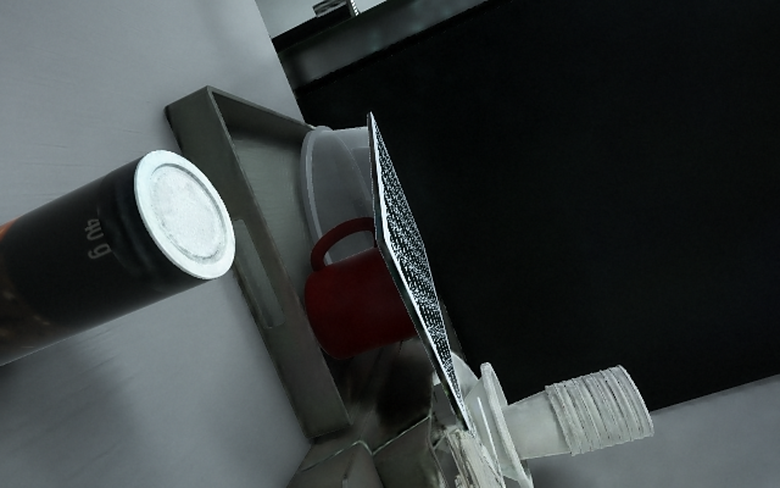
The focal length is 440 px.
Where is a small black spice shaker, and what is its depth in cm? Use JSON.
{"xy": [40, 260], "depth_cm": 11.7}
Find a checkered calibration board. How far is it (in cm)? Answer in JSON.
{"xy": [411, 303], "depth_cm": 29.0}
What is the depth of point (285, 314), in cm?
30.9
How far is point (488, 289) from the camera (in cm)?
69.6
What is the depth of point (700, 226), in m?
0.639
